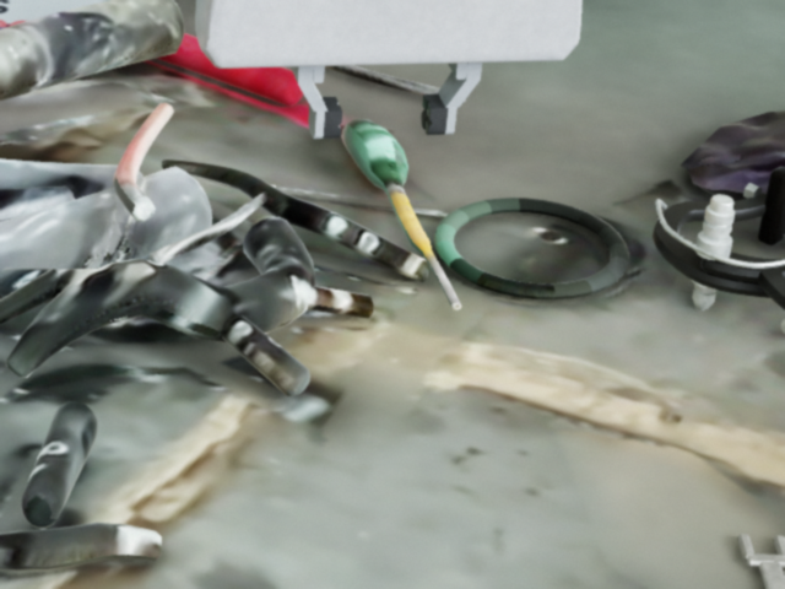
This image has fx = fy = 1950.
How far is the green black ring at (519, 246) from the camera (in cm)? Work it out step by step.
Physical size ≈ 9.9 cm
Edges: (434, 237), (628, 259)
Size in the image = √((628 − 434)² + (259 − 237)²) = 195 px
Distance = focal length × physical size / size in the image = 1950 × 9.9 / 195 = 99.0 cm
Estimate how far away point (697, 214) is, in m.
1.005
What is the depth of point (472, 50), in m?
1.019
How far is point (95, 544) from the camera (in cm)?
74.9
